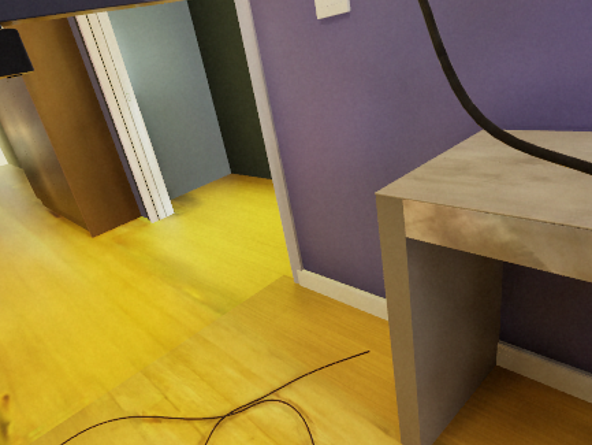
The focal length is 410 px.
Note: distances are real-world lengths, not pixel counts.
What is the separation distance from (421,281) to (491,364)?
621 millimetres

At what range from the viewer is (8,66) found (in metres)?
0.207

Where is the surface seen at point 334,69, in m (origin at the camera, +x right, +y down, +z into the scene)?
(0.118, -0.483, 1.344)

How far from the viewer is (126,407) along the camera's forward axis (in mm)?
1429

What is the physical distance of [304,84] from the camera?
1458 millimetres

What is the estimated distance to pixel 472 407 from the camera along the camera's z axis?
1216mm

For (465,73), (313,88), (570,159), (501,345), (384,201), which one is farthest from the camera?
(313,88)

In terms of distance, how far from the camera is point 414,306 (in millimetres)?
909

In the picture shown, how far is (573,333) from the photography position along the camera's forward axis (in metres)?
1.148

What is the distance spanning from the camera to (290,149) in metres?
1.648

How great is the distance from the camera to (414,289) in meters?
0.894

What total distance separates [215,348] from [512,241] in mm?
1280

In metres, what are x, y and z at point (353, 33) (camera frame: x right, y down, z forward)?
(0.165, -0.549, 1.245)

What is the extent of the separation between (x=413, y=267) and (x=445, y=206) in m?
0.185

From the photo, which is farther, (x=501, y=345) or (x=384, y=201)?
(x=501, y=345)

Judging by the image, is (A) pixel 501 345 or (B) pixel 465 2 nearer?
(B) pixel 465 2

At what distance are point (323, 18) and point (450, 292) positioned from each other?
888mm

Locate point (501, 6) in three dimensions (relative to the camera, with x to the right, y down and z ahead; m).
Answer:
(0.450, -0.474, 0.964)

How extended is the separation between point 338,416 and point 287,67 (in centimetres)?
117.6

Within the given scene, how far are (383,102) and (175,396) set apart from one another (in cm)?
122.0

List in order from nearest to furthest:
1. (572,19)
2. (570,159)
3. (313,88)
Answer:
1. (570,159)
2. (572,19)
3. (313,88)

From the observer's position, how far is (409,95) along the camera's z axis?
1201mm
